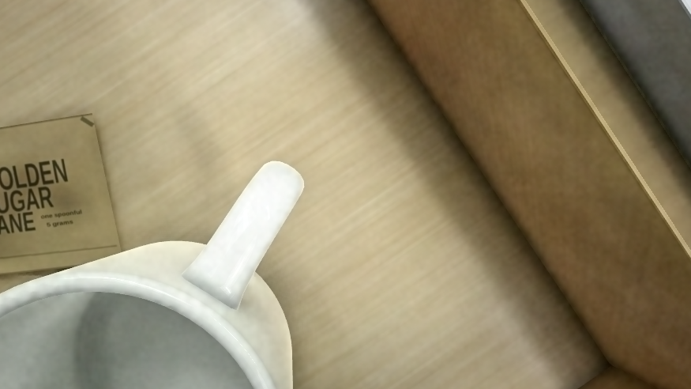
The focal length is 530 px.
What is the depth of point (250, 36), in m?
0.19
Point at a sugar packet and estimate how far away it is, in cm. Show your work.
Position in the image: (0, 217)
Endpoints: (11, 125), (34, 271)
Span in the image = √((34 − 11)² + (271 − 125)²) = 148 px
Real span ≈ 5.3 cm
Depth = focal length × real span / span in the image = 530 × 5.3 / 148 = 19.0 cm
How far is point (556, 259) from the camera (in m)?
0.18
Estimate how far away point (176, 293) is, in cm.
10.1
